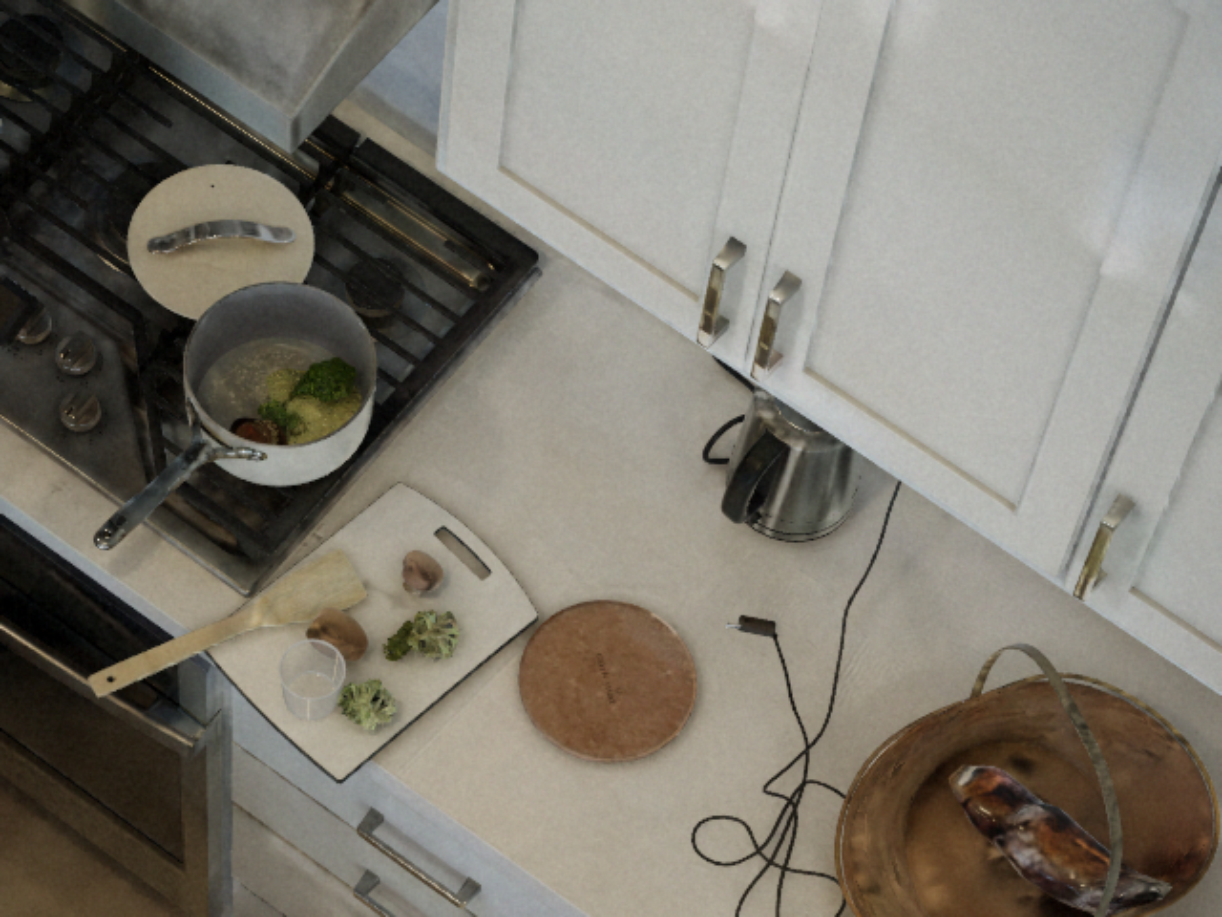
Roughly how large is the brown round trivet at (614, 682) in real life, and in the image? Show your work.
Real size ≈ 18.7 cm
Opposite edges: (517, 682), (696, 682)
Size in the image = 696 - 517 = 179 px
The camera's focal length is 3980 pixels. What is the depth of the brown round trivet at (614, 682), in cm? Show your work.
Depth = focal length × real size / size in the image = 3980 × 18.7 / 179 = 415.8 cm
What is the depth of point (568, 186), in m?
3.709
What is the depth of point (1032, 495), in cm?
357.7
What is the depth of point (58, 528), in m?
4.192
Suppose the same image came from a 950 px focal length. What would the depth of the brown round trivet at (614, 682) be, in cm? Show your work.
Depth = focal length × real size / size in the image = 950 × 18.7 / 179 = 99.2 cm
